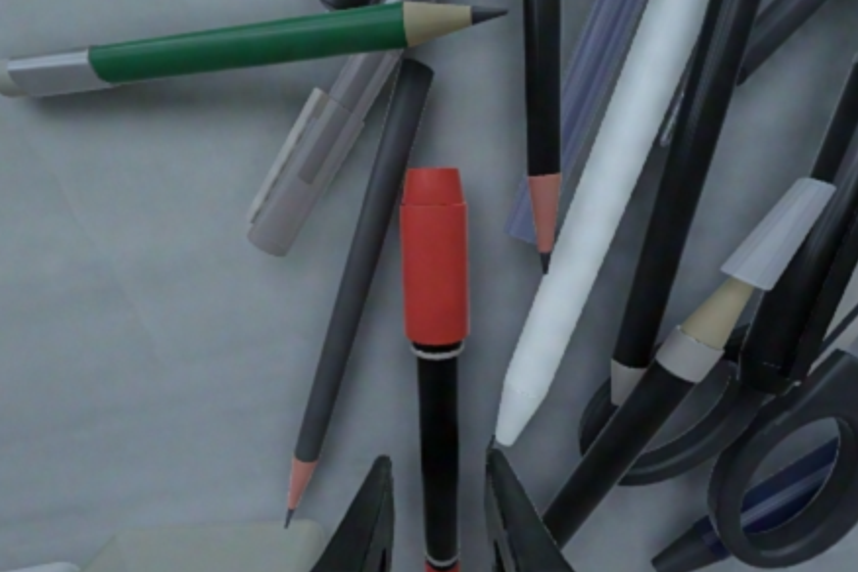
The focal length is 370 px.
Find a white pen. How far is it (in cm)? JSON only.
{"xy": [524, 381], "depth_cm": 8.9}
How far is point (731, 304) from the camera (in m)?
0.071
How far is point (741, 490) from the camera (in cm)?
9.1
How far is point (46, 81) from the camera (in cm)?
7.4
